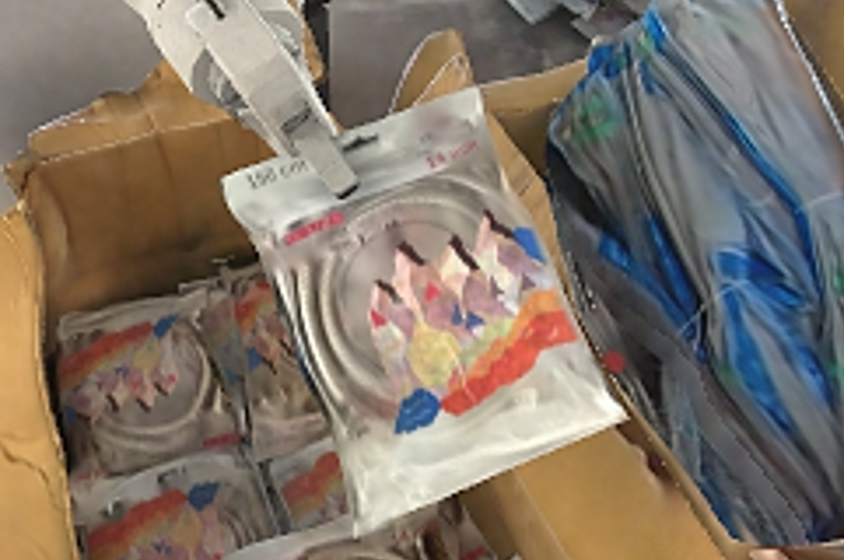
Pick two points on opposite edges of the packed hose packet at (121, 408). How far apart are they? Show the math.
True size ≈ 15.2 cm
Edges: (63, 421), (220, 388)
Size in the image = √((220 − 63)² + (421 − 388)²) = 160 px
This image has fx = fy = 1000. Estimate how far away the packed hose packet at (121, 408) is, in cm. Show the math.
Depth = focal length × true size ÷ size in the image = 1000 × 15.2 ÷ 160 = 95.0 cm
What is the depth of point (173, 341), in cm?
103.6
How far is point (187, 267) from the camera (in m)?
1.102
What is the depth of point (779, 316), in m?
1.044
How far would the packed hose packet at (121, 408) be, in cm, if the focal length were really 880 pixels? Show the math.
Depth = focal length × true size ÷ size in the image = 880 × 15.2 ÷ 160 = 83.6 cm
